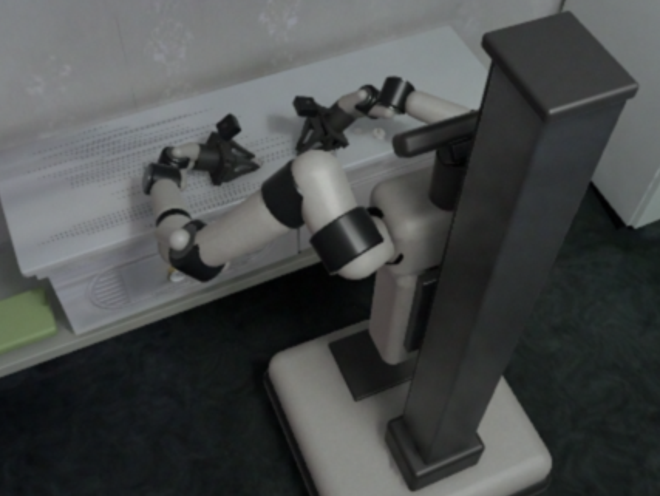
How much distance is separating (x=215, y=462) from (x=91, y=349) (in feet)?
1.41

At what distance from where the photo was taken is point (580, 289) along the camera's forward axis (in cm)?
207.6

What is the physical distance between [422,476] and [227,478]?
0.48 metres

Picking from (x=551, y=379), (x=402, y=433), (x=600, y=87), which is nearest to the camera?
(x=600, y=87)

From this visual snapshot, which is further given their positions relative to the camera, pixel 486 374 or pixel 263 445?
pixel 263 445

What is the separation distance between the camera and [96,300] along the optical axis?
1.73 meters

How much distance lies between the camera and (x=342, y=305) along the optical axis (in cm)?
202.7

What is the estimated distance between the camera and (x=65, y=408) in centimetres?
184.4

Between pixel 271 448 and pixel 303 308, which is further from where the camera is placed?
pixel 303 308

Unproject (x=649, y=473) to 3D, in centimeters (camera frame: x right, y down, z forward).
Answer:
(73.0, 51.5, 179.1)

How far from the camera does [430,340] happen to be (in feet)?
4.11

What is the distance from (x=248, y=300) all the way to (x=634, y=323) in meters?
1.00

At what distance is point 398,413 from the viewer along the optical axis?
65.26 inches

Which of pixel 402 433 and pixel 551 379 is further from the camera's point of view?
pixel 551 379

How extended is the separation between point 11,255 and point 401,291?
113.5 centimetres

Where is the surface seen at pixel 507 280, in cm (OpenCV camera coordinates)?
(22.7, 4.1, 99.8)

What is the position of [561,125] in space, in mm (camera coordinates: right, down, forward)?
(228, -120, 766)

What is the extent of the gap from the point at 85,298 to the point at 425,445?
0.79m

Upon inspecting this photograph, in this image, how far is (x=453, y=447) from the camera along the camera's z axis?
4.879 ft

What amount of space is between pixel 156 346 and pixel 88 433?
25.6cm

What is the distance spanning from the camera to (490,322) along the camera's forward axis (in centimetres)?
108.3

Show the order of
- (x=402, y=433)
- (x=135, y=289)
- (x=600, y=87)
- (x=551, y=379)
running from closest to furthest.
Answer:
1. (x=600, y=87)
2. (x=402, y=433)
3. (x=135, y=289)
4. (x=551, y=379)

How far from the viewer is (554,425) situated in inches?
72.91
